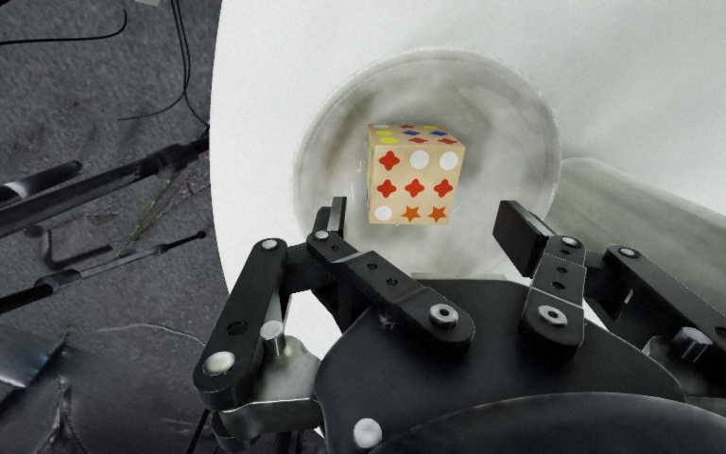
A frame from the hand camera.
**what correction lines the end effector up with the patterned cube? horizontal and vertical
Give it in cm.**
Adjust 0.4 cm to the right and 1.0 cm up.

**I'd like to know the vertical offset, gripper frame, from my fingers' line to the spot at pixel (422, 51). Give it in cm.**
I'd say 7.6 cm up.

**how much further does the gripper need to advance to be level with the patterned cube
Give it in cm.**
Roughly 2.3 cm ahead of the tips.

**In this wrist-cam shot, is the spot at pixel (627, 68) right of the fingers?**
Yes.

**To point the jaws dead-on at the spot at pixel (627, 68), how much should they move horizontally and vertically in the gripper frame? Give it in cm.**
To center the spot at pixel (627, 68) on the tool axis, the gripper moves 16.0 cm to the right and 6.6 cm up.

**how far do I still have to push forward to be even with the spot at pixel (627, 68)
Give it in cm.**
9.0 cm from the fingertips.

